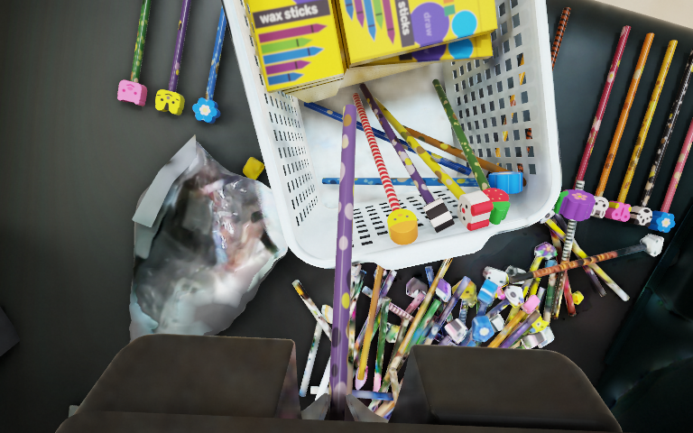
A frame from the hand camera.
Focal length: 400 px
Question: Which sits in front relative to the camera, the purple pencil located at (347, 133) or the yellow pencil located at (475, 215)?
A) the yellow pencil
B) the purple pencil
Answer: B

Question: Tell me the distance from the viewpoint to the yellow crayon box located at (311, 35).
A) 25.0 centimeters
B) 17.0 centimeters
Answer: A

Question: Checking: how far is the pink pencil located at (658, 219) from my camera right now?
A) 43.7 centimeters
B) 86.9 centimeters
C) 22.0 centimeters
D) 11.1 centimeters
Answer: A

